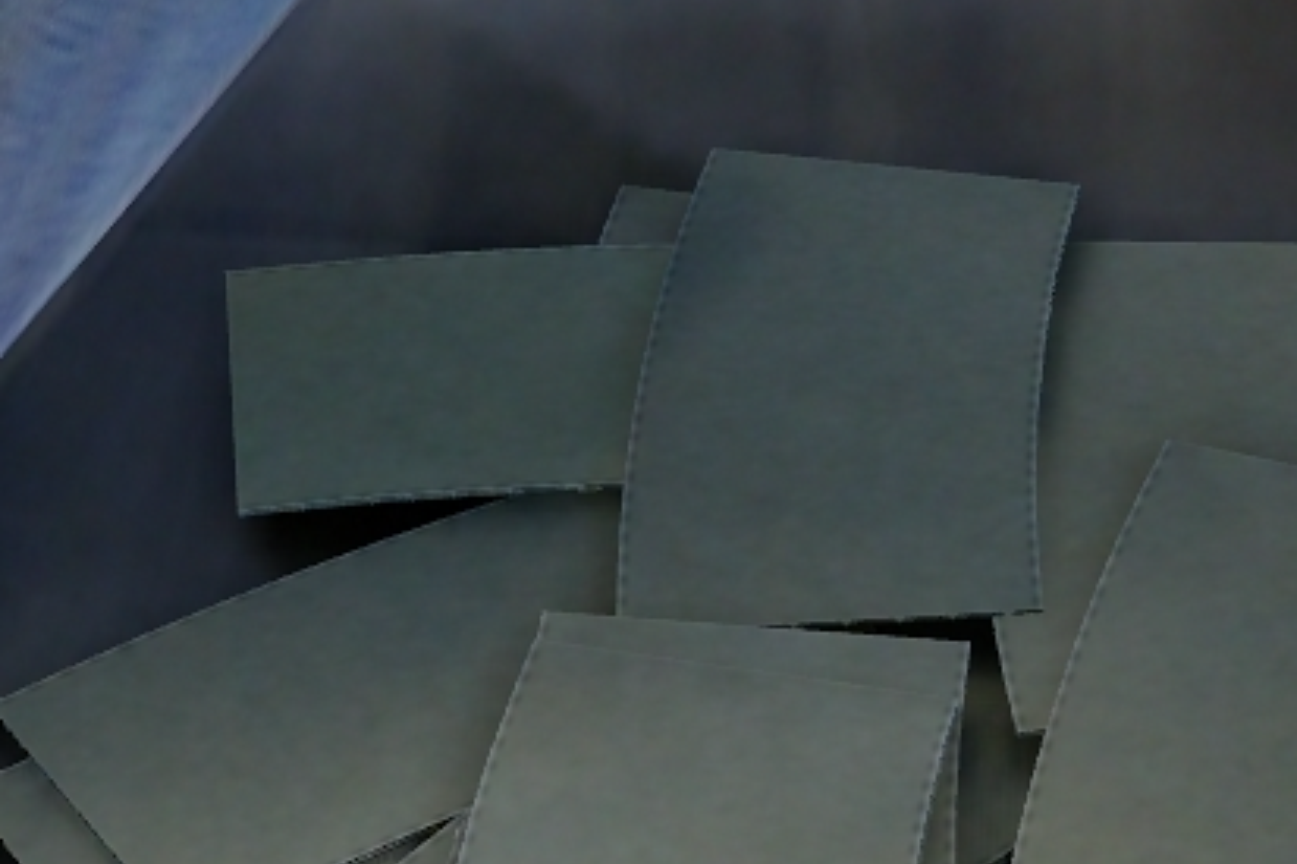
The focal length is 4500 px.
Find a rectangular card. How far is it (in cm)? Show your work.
Pixel: (774, 388)
Endpoints: (641, 379), (1039, 415)
Size in the image = √((1039 - 641)² + (415 - 379)²) = 400 px
Physical size ≈ 6.1 cm
Distance from the camera = focal length × physical size / size in the image = 4500 × 6.1 / 400 = 68.6 cm
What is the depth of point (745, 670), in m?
0.632
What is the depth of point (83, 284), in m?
0.709
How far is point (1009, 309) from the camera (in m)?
0.701
